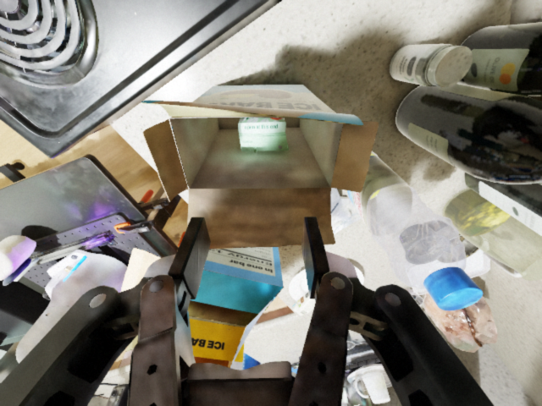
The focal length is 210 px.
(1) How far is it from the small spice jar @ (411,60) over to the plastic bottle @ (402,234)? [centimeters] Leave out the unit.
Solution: 23.1
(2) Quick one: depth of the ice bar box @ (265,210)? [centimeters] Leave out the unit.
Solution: 20.1
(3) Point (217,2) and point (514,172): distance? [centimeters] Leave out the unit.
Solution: 37.1
